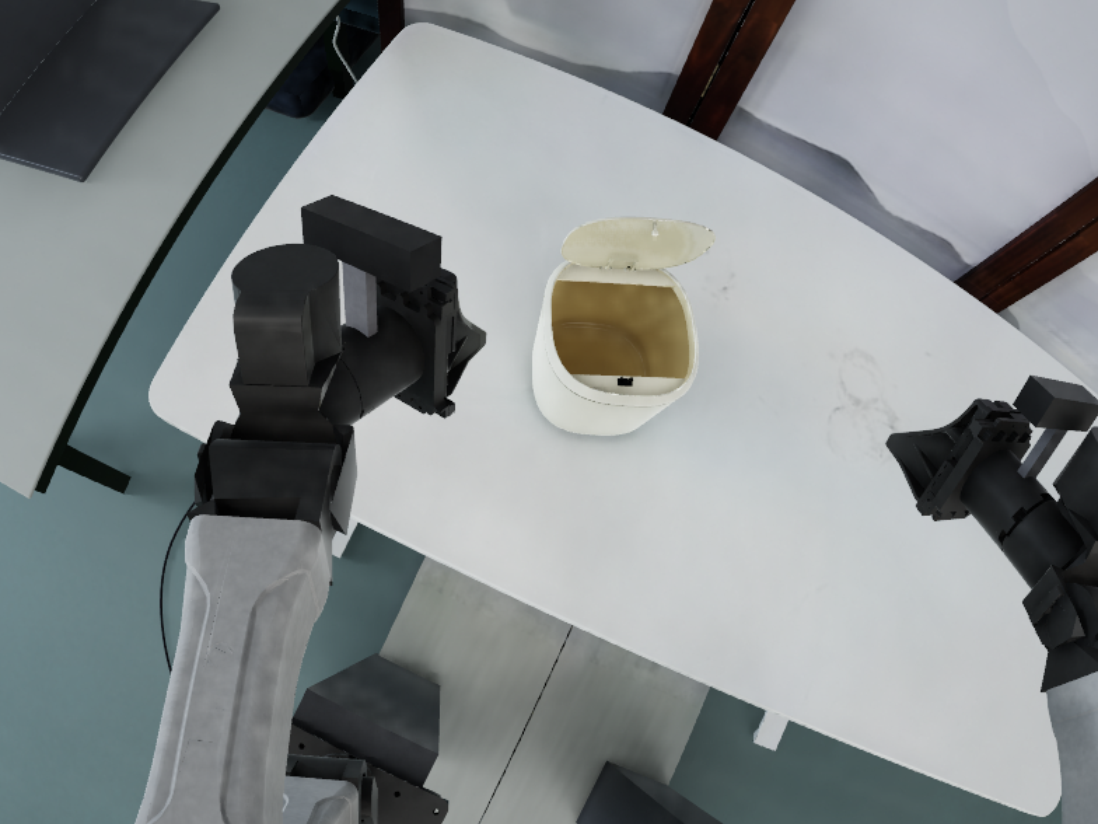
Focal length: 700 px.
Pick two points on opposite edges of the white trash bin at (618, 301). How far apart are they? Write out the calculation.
Physical size: about 13.8 cm
Edges: (540, 314), (697, 336)
Size in pixels = sqrt((697 - 540)^2 + (336 - 314)^2) = 159 px
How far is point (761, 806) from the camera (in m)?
1.336
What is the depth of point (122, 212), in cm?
68.2
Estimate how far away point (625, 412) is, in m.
0.596
